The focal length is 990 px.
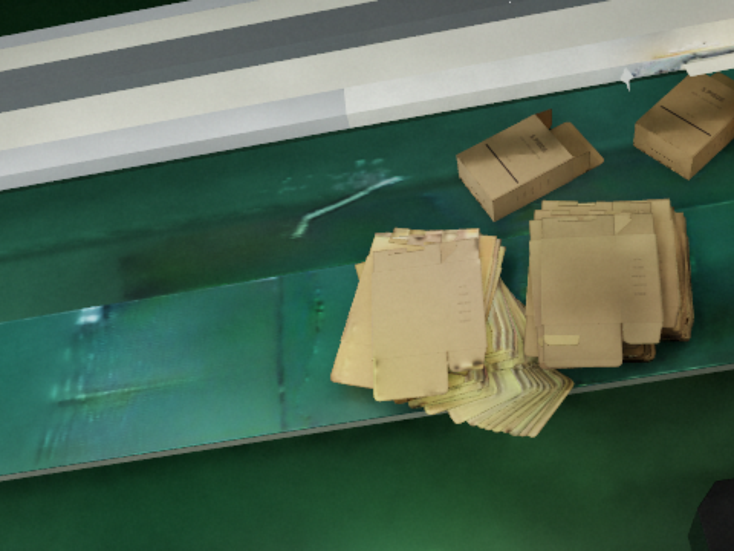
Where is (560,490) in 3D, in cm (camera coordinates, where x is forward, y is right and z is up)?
(273.8, 53.3, -59.2)

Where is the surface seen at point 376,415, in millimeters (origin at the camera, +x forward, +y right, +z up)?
(2153, 22, -303)

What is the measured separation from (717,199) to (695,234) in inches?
4.51

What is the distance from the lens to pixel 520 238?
92.13 inches

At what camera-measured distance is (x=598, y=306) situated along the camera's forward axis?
2114 millimetres

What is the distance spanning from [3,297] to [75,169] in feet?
2.110

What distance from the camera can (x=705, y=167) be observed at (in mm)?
2365

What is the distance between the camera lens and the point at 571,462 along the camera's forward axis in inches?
109.25

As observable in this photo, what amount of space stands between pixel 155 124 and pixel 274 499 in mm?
1282

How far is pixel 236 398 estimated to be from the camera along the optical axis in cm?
222.9

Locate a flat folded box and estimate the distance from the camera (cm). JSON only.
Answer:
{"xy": [360, 342], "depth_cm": 218.0}

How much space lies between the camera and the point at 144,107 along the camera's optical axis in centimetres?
203.9

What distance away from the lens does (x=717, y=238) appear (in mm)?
2256

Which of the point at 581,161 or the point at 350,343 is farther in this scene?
the point at 581,161

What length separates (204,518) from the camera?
2858 mm

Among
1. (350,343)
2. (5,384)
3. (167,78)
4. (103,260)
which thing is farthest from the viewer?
(103,260)

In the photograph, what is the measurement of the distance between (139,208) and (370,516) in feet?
3.471

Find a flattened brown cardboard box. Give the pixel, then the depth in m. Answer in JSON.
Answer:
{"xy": [607, 254], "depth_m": 2.175}
